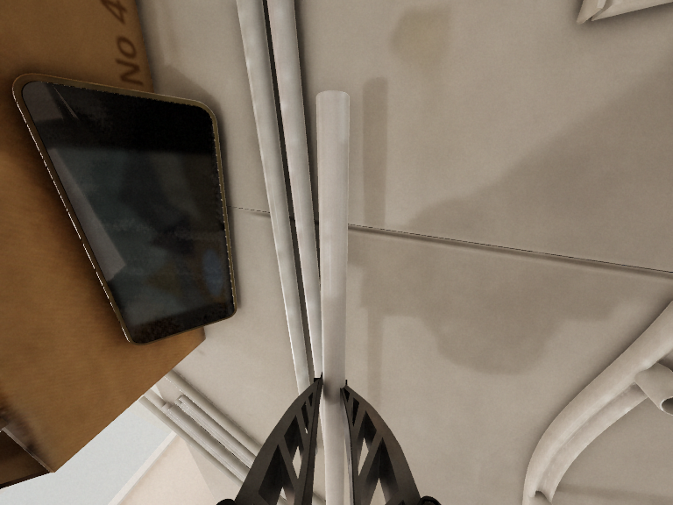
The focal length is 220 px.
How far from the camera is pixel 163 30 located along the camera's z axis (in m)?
0.131

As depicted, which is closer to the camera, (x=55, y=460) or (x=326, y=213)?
(x=326, y=213)

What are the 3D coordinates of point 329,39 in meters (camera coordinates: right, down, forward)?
(-0.003, -0.102, 0.107)

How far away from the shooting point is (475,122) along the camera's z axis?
102 millimetres

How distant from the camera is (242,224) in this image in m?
0.172

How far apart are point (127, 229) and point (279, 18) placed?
0.141 metres

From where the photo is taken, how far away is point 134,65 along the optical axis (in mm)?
135

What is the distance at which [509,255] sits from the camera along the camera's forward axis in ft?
0.393

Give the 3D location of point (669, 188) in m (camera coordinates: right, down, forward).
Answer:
(0.135, -0.026, 0.091)

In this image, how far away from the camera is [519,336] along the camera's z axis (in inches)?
5.37

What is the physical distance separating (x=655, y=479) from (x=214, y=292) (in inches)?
13.17

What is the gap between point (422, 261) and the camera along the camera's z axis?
0.450 feet

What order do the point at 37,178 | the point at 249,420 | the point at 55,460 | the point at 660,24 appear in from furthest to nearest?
1. the point at 249,420
2. the point at 55,460
3. the point at 37,178
4. the point at 660,24

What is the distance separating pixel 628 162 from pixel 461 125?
67 millimetres

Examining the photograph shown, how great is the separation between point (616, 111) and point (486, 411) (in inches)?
7.61

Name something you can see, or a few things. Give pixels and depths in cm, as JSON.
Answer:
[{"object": "black smartphone", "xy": [173, 241], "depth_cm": 15.3}, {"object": "white pole", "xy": [335, 231], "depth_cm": 8.8}, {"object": "loose pole", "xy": [208, 437], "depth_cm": 38.7}, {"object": "white side support", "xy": [542, 478], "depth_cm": 16.8}]

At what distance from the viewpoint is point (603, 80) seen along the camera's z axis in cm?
8.5

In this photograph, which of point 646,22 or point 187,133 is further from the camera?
point 187,133
